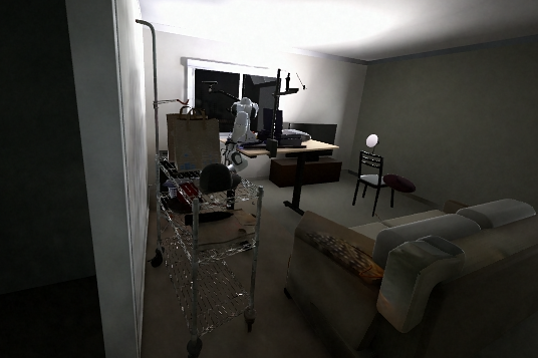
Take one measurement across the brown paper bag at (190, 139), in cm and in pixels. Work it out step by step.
True size ≈ 30.6 cm
Edges: (173, 140), (219, 138)
Size in the image = √((219 - 173)² + (140 - 138)²) = 46 px
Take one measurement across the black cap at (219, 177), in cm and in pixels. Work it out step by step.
True size ≈ 14.2 cm
Edges: (219, 163), (219, 191)
Size in the image = 191 - 163 = 28 px
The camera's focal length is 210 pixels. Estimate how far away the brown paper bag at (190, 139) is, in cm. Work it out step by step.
Distance from the camera = focal length × true size / size in the image = 210 × 30.6 / 46 = 139.7 cm
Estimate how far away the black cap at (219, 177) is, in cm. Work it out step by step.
Distance from the camera = focal length × true size / size in the image = 210 × 14.2 / 28 = 106.5 cm
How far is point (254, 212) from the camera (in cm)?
295.5
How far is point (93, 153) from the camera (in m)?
0.83
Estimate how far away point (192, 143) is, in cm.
141.9
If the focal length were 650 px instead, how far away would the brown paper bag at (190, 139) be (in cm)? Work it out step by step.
Distance from the camera = focal length × true size / size in the image = 650 × 30.6 / 46 = 432.4 cm
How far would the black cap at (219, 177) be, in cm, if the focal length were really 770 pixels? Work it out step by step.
Distance from the camera = focal length × true size / size in the image = 770 × 14.2 / 28 = 390.5 cm
